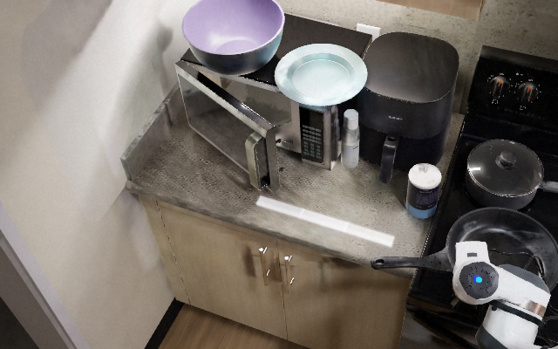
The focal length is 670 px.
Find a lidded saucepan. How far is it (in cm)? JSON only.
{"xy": [507, 167], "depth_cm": 173.0}
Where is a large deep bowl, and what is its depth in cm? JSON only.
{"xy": [215, 27], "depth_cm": 193.9}
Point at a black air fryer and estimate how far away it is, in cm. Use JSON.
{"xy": [398, 86], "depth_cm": 177.3}
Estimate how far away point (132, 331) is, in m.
2.35
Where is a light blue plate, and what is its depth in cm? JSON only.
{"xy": [306, 82], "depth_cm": 181.7}
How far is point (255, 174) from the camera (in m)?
1.81
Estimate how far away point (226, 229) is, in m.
2.03
